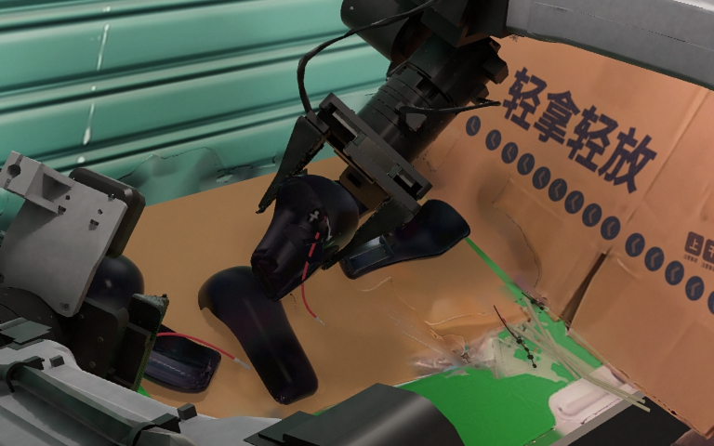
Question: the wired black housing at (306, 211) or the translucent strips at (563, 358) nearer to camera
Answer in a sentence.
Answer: The wired black housing is in front.

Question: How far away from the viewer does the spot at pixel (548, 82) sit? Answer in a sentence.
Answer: The camera is 836 millimeters from the spot at pixel (548, 82).

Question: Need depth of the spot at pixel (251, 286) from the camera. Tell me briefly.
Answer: Somewhere near 745 millimeters.

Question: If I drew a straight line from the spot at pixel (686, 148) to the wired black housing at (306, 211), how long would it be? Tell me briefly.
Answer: About 358 millimeters.

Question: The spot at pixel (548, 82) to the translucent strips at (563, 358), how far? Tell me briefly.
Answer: Around 273 millimeters, point to point.

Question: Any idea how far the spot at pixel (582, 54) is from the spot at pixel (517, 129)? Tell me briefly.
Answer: Best guess: 105 millimeters.

